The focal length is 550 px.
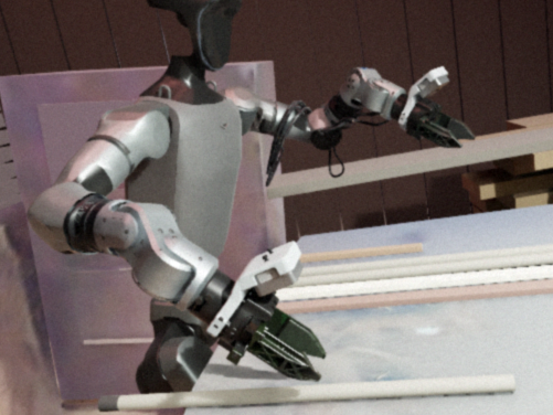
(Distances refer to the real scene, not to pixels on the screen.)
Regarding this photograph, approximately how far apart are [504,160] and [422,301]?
1.152 meters

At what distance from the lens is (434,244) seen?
896 mm

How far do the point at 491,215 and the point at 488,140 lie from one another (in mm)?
640

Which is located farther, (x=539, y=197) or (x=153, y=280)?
(x=539, y=197)

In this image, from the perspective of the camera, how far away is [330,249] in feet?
3.169

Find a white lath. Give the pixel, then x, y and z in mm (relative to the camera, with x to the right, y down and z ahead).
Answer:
(472, 277), at (267, 96, 725)

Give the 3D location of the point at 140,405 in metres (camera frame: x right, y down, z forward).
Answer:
(-0.143, 0.210, 0.600)

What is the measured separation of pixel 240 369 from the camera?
64.6 centimetres

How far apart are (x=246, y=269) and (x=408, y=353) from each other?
22.0cm

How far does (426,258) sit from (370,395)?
12.76 inches

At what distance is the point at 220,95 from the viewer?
95.2 centimetres

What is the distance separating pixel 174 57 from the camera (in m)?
0.879

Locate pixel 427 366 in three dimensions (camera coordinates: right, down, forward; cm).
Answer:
(16.0, 16.9, 57.1)

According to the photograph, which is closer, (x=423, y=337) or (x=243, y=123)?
(x=423, y=337)

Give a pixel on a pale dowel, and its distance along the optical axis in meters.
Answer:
(364, 391), 0.535 meters

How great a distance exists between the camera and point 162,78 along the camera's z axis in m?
0.891

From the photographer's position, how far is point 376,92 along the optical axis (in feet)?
3.050

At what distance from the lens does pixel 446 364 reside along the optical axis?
0.567 metres

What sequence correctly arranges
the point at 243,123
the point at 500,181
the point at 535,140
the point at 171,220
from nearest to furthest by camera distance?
the point at 171,220 < the point at 243,123 < the point at 535,140 < the point at 500,181
